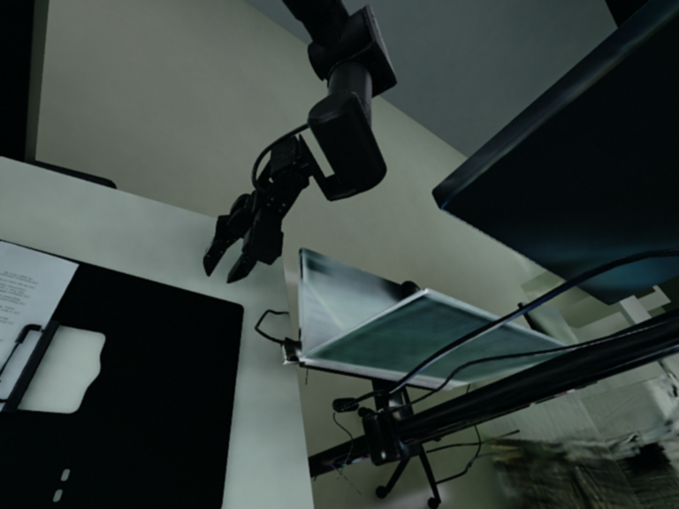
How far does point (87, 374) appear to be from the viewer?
0.447 m

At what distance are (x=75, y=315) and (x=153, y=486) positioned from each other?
0.255 meters

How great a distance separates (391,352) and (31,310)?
1.618ft

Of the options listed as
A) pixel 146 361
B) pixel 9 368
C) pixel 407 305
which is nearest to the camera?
pixel 407 305

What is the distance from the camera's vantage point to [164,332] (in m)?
0.536

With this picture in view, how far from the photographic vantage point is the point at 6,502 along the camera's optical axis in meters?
0.345

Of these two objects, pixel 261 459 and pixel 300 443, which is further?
pixel 300 443

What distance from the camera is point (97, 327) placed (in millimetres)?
483

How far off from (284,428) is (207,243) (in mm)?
386

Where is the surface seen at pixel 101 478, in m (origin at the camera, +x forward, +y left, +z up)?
(0.397, 0.285, -0.268)

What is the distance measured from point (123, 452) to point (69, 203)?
0.407 metres

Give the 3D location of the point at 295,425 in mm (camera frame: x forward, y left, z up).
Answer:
(584, 77, -300)

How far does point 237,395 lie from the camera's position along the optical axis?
55.2cm

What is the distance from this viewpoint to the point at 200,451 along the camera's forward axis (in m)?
0.474

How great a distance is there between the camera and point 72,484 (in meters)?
0.380

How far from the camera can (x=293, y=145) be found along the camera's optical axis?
47.0 centimetres

